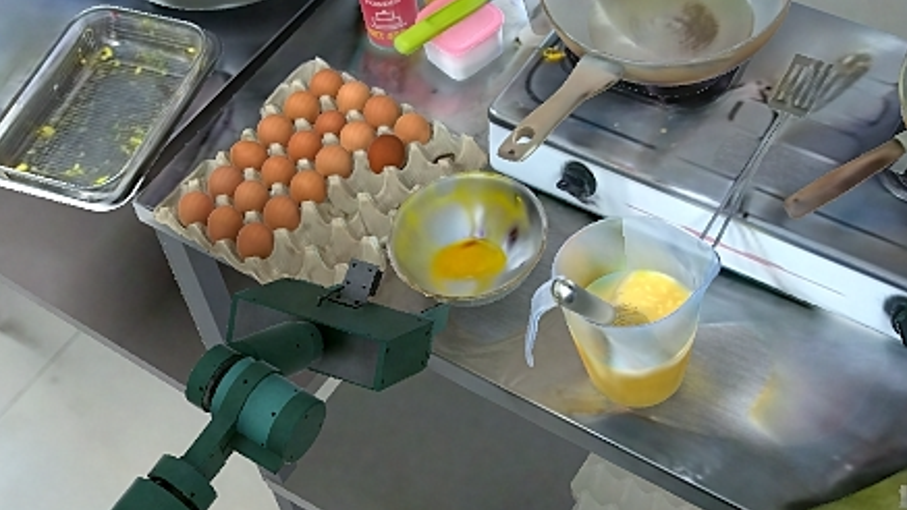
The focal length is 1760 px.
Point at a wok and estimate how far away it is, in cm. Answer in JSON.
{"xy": [619, 3], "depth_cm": 215.8}
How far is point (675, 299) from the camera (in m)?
1.92
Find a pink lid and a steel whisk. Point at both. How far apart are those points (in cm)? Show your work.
Pink lid: pixel (468, 34), depth ≈ 225.8 cm
Steel whisk: pixel (600, 312), depth ≈ 181.3 cm
Gap across the image ≈ 34.4 cm
Depth gap = 225.8 − 181.3 = 44.5 cm
Total distance = √(gap across the image² + depth gap²) = √(34.4² + 44.5²) = 56.2 cm
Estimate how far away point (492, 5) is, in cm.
228.6
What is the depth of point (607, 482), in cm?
261.4
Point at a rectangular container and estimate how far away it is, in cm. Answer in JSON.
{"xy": [102, 63], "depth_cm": 236.7}
